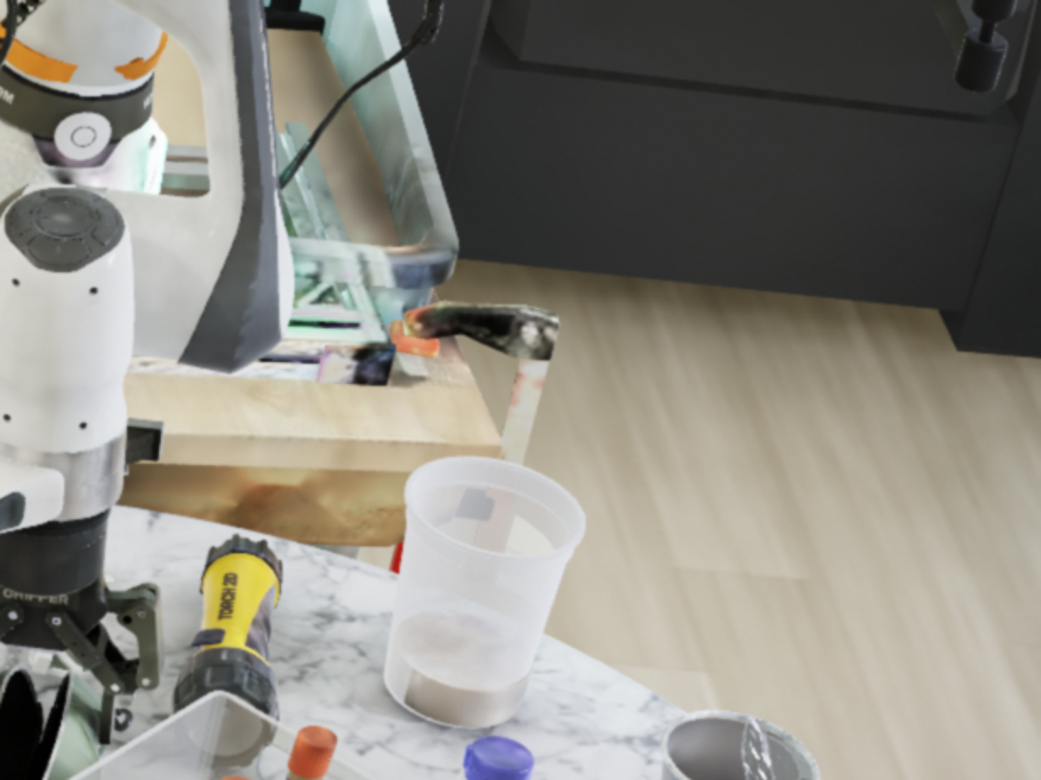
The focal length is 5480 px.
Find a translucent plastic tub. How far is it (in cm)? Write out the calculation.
Pixel: (446, 621)
Edge pixels: (470, 727), (500, 460)
Apparent span = sqrt((500 - 470)^2 + (727 - 460)^2) = 269 px
Actual span ≈ 17.1 cm
Depth = focal length * actual span / apparent span = 5480 * 17.1 / 269 = 348.4 cm
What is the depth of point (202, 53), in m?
3.134
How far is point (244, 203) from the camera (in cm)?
316.3
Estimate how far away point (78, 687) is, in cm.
328.7
